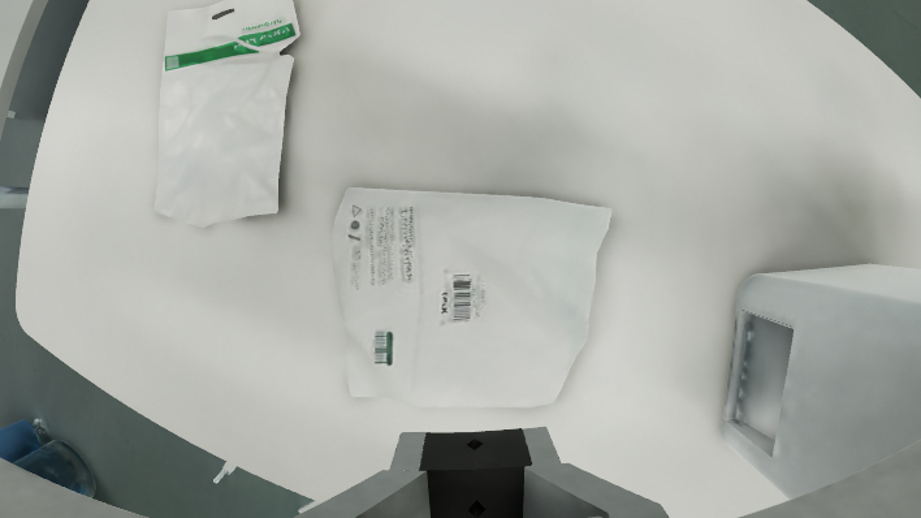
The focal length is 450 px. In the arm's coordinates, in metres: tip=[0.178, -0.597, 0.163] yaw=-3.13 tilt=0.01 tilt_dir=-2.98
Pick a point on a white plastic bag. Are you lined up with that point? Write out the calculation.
White plastic bag: at (450, 322)
Spot straight below the gripper: (464, 289)
Offset right in the picture ≈ -0.011 m
Offset up in the picture ≈ -0.024 m
Picture right, in the arm's axes = (cos(yaw), sin(yaw)) = (cos(-3.13), sin(-3.13)) = (-1.000, -0.012)
Picture up, in the arm's axes = (-sin(yaw), cos(yaw)) = (0.012, -1.000)
Move = offset right × picture right + offset up × picture up = -0.011 × (-1.000, -0.012) + (-0.024) × (0.012, -1.000) = (0.011, 0.024) m
New position = tip + move = (0.178, -0.597) + (0.011, 0.024) = (0.189, -0.573) m
Distance to move = √(0.011² + 0.024²) = 0.026 m
Lined up (within 0.02 m)? 0.026 ≥ 0.02, so no
